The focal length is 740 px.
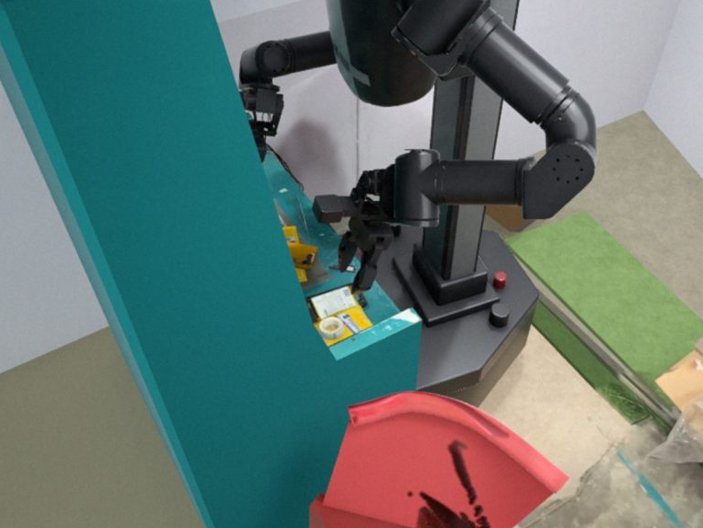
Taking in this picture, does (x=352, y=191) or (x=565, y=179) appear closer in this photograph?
(x=565, y=179)

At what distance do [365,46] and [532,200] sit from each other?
411mm

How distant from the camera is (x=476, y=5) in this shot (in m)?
1.10

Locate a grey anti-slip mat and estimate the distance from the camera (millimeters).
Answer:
(319, 276), 1626 millimeters

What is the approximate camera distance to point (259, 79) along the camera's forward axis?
1.62 meters

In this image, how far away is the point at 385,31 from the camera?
1.24 metres

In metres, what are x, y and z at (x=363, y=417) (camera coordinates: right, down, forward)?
(0.023, 0.284, 1.362)

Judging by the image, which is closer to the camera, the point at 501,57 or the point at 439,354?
the point at 501,57

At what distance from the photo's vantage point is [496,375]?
208.9 cm

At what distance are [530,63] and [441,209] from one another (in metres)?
0.73

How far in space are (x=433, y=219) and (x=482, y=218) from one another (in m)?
0.59

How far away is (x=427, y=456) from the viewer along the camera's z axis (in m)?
1.41

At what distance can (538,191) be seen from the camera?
1113mm

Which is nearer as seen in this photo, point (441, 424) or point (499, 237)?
point (441, 424)

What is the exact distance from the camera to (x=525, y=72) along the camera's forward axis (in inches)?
42.94

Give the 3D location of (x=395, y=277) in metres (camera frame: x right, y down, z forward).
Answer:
(0.124, 0.039, 2.087)

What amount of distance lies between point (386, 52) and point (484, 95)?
317 mm

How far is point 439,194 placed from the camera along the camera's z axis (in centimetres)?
121.1
